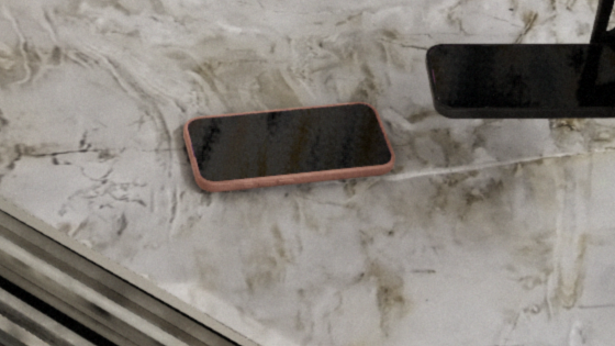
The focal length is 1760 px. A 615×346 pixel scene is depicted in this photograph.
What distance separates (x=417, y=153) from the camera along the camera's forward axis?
52.47 inches

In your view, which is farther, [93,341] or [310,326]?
[93,341]

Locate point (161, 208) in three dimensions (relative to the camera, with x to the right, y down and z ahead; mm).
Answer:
(-105, 25, 1271)

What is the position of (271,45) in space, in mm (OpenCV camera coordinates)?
(-29, -102, 1413)

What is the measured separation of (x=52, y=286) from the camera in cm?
124.4

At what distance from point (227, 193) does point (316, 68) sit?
0.527ft

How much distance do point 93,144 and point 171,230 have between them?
0.347 ft

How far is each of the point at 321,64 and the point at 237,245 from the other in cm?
21.3

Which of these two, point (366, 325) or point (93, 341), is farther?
point (93, 341)

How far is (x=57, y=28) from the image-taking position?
1.412 m

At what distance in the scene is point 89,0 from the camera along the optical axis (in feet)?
4.727

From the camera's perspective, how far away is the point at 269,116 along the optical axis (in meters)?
1.335

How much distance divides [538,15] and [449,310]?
1.137 feet

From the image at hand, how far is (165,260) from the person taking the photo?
1.235 meters

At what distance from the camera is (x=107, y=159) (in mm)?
1304

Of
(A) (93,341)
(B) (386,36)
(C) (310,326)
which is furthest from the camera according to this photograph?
(B) (386,36)

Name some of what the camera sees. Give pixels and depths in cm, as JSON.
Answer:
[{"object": "phone", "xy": [572, 86], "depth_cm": 126.0}]

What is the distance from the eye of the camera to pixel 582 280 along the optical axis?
1249 millimetres
